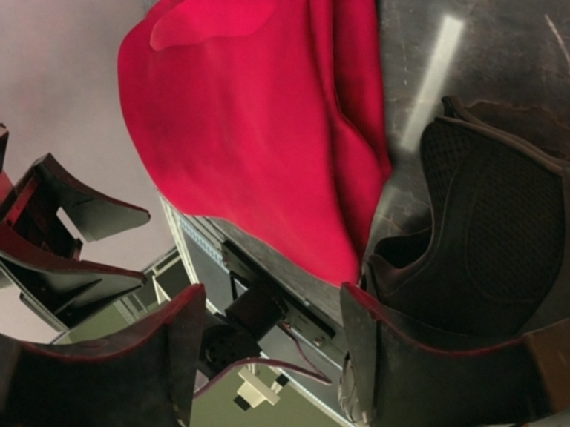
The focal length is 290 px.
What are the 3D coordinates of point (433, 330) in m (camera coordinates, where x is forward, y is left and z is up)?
(0.072, -0.044, -0.035)

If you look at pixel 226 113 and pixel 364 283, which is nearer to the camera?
pixel 364 283

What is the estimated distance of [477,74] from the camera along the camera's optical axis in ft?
0.319

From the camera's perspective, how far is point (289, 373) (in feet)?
2.191

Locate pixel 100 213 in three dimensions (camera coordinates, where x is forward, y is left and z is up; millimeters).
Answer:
(231, 173, 0)

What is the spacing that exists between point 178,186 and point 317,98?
0.220 meters

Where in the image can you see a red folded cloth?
(259, 146)

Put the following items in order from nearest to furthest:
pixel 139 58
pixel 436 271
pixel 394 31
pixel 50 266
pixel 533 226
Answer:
pixel 533 226, pixel 436 271, pixel 394 31, pixel 50 266, pixel 139 58

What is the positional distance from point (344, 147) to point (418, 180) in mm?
47

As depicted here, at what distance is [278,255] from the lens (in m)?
0.321

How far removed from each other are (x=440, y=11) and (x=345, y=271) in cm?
17.4

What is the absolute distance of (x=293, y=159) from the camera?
162mm

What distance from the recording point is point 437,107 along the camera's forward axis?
4.74 inches

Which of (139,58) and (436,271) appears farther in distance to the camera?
(139,58)

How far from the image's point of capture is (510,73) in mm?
85

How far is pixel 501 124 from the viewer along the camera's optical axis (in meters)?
0.101

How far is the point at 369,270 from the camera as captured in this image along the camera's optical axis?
0.482ft

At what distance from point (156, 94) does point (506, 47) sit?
26.1cm
